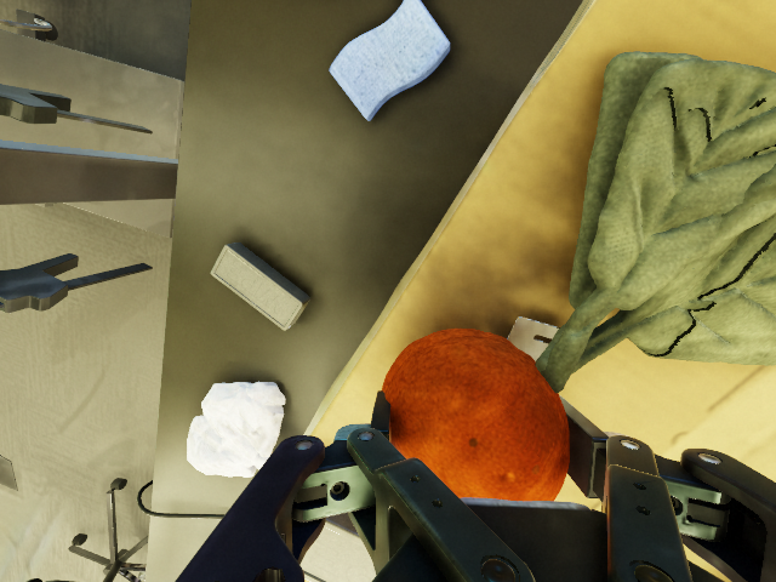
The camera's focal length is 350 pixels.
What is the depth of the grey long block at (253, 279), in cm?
44.7
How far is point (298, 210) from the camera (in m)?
0.443
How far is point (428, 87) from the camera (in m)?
0.377
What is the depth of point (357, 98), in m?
0.374
